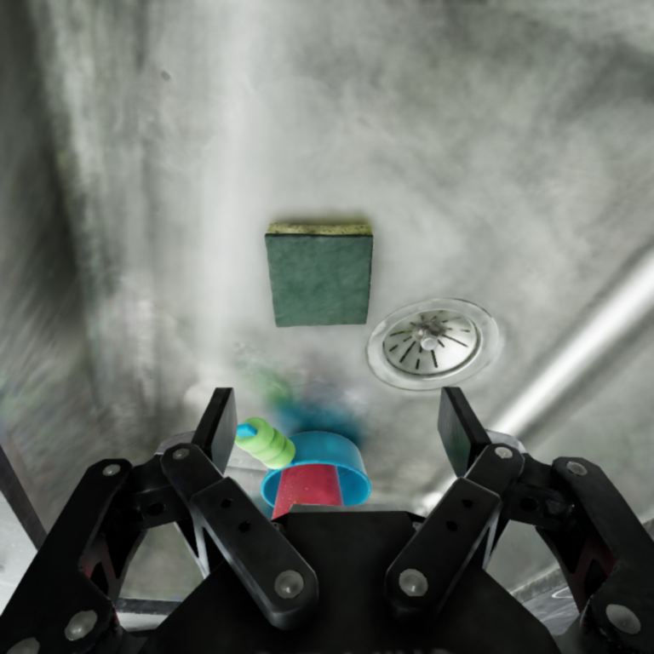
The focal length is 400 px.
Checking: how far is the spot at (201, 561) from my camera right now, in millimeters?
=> 114 millimeters
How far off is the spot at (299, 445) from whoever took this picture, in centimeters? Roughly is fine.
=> 41 centimeters
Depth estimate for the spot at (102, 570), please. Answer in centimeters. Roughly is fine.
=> 10 centimeters
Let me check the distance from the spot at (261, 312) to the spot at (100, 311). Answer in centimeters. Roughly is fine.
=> 12 centimeters
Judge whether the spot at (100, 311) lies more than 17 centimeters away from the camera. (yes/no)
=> yes
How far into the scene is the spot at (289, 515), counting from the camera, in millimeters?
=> 107 millimeters
